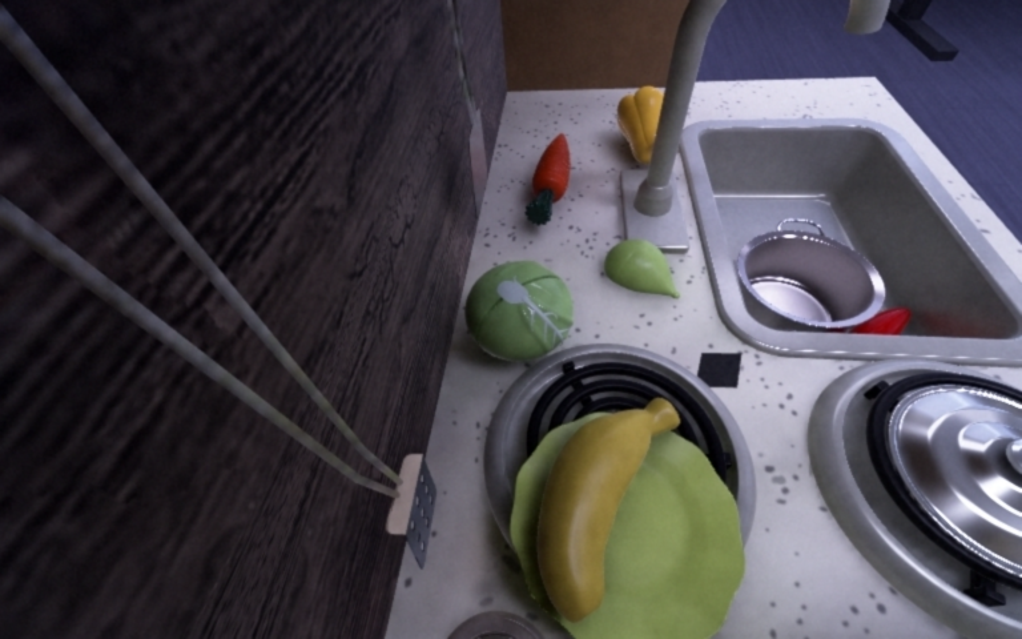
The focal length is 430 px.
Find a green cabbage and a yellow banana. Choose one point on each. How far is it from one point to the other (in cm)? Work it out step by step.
Green cabbage: pixel (531, 309), depth ≈ 23.7 cm
Yellow banana: pixel (571, 585), depth ≈ 15.6 cm
Difference in the image plane ≈ 10.3 cm
Depth difference = 23.7 − 15.6 = 8.1 cm
Total distance = √(difference in the image plane² + depth difference²) = √(10.3² + 8.1²) = 13.1 cm
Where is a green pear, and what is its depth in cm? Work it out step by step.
Position in the image: (628, 266)
Edges: (604, 259), (670, 270)
Apparent size = √((670 − 604)² + (270 − 259)²) = 67 px
Real size ≈ 4.5 cm
Distance = focal length × real size ÷ apparent size = 430 × 4.5 ÷ 67 = 28.9 cm
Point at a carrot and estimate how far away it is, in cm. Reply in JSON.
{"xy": [559, 163], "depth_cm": 35.0}
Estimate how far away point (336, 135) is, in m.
0.135
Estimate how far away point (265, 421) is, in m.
0.108
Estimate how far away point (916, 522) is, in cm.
18.7
